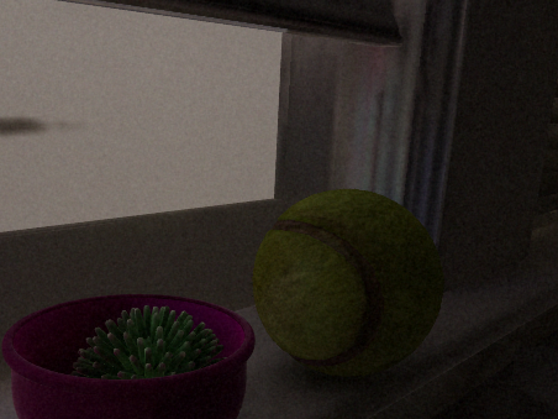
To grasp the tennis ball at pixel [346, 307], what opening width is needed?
5.9 cm.
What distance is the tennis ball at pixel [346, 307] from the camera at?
17.8 cm.
